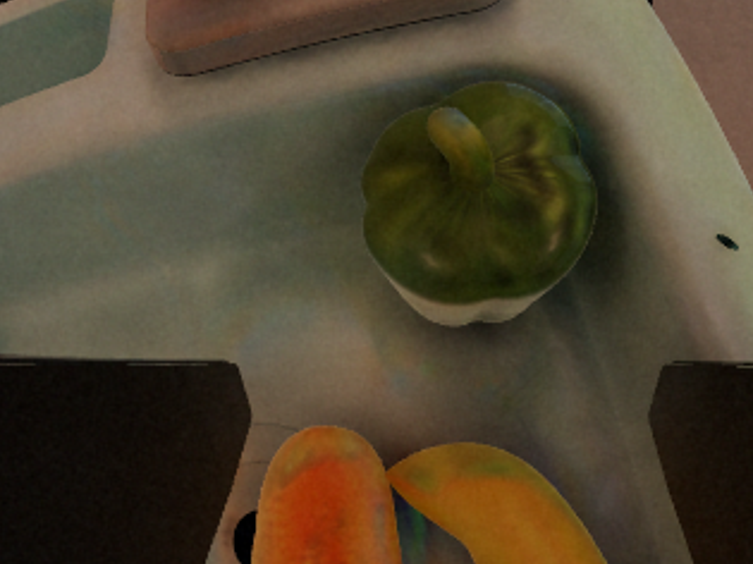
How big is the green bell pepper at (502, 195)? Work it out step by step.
True size ≈ 4.5 cm
Endpoints: (370, 254), (582, 160)
Size in pixels = √((582 − 370)² + (254 − 160)²) = 232 px
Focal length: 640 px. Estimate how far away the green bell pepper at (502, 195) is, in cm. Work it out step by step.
Distance from the camera = focal length × true size ÷ size in pixels = 640 × 4.5 ÷ 232 = 12.4 cm
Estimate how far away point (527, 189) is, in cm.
11.7
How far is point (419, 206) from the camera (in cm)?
11.6
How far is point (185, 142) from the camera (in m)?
0.129
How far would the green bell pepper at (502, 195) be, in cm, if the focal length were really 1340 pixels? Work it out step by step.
Distance from the camera = focal length × true size ÷ size in pixels = 1340 × 4.5 ÷ 232 = 26.0 cm
